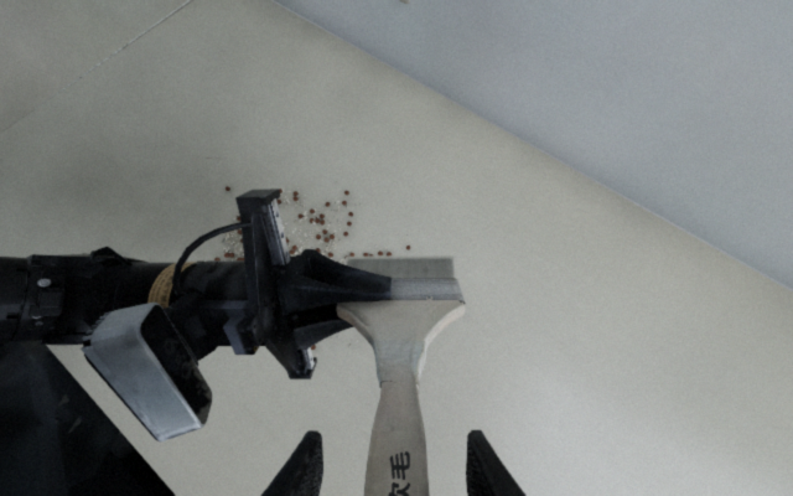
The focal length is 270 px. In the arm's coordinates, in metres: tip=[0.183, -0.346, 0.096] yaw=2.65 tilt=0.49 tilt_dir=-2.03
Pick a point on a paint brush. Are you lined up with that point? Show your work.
Paint brush: pixel (392, 342)
Where the gripper would land: (395, 438)
Offset right in the picture ≈ -0.002 m
Offset up in the picture ≈ 0.040 m
Picture right, in the arm's axes = (cos(yaw), sin(yaw)) = (cos(2.65), sin(2.65)) = (-0.882, 0.472)
Picture up, in the arm's axes = (-sin(yaw), cos(yaw)) = (-0.472, -0.882)
Move = offset right * picture right + offset up * picture up = -0.002 * (-0.882, 0.472) + 0.040 * (-0.472, -0.882) = (-0.017, -0.036) m
Goal = tip + move = (0.183, -0.346) + (-0.017, -0.036) = (0.166, -0.382) m
Distance to move = sqrt((-0.017)^2 + (-0.036)^2) = 0.040 m
Lined up (within 0.02 m)? 0.040 >= 0.02, so no
